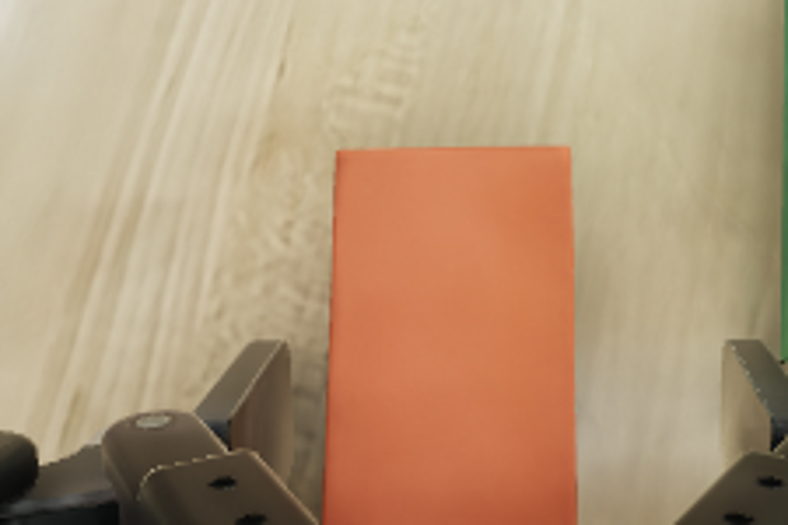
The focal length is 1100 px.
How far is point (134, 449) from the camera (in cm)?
12.5
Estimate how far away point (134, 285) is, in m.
0.198
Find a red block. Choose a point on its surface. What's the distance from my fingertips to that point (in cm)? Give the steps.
Where the fingertips would meet: pixel (505, 386), depth ~ 18.7 cm
Red block: pixel (471, 299), depth ~ 16.1 cm
Ahead = object depth - fingertip depth = 16.1 - 18.7 = -2.6 cm
Right of the fingertips ~ -0.5 cm
Down from the fingertips ~ -1.7 cm
Distance = sqrt(ahead**2 + right**2 + down**2) = sqrt((-2.6)**2 + (-0.5)**2 + (-1.7)**2) = 3.1 cm
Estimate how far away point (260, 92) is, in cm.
20.9
